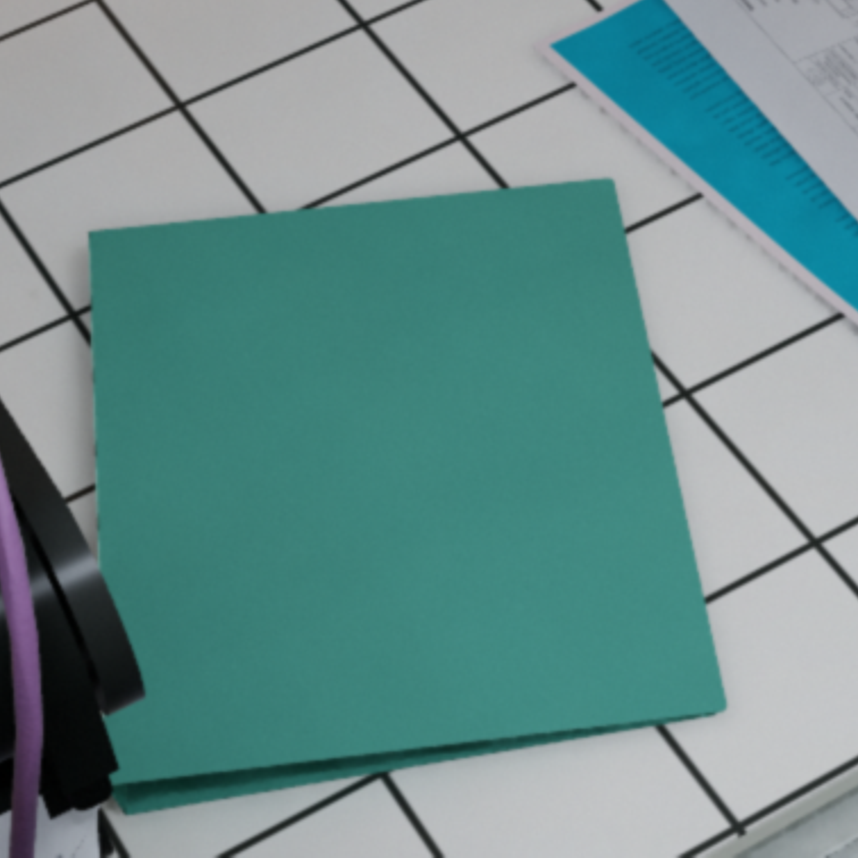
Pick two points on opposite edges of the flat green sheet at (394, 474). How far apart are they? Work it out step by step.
Physical size ≈ 24.0 cm
Edge pixels: (98, 525), (667, 428)
Size in the image = √((667 - 98)² + (525 - 428)²) = 577 px
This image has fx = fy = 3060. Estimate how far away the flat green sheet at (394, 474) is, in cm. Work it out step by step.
Depth = focal length · physical size / size in the image = 3060 · 24.0 / 577 = 127.3 cm
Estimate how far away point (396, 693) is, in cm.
119.4
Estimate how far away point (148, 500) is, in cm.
126.8
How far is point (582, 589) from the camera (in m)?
1.231
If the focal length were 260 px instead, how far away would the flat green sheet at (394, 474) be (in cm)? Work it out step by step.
Depth = focal length · physical size / size in the image = 260 · 24.0 / 577 = 10.8 cm
